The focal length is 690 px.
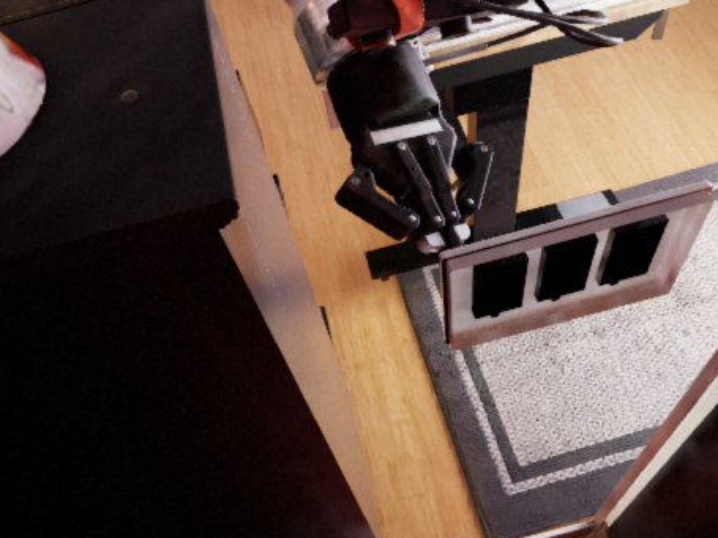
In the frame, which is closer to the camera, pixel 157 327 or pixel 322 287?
pixel 157 327

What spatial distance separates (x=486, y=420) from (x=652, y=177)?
82.6cm

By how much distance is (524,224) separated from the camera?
67.03 inches

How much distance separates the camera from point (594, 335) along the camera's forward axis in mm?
1691

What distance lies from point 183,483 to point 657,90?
182.4cm

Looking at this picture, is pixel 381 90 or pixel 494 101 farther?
pixel 494 101

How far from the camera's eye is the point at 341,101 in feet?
1.648

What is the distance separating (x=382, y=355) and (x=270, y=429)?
1033mm

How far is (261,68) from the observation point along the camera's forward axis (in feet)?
7.628

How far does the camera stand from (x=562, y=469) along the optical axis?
5.072 ft

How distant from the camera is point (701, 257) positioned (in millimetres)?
1760

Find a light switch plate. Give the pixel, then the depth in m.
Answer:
(609, 261), 0.479 m

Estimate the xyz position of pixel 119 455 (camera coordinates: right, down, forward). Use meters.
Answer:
(-0.237, 0.183, 0.683)

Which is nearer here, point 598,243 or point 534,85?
point 598,243

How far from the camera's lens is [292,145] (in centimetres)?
212.7

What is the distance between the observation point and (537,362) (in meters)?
1.674

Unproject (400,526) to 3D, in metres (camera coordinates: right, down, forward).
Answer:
(0.085, 0.550, 1.533)

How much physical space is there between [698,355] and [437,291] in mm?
606
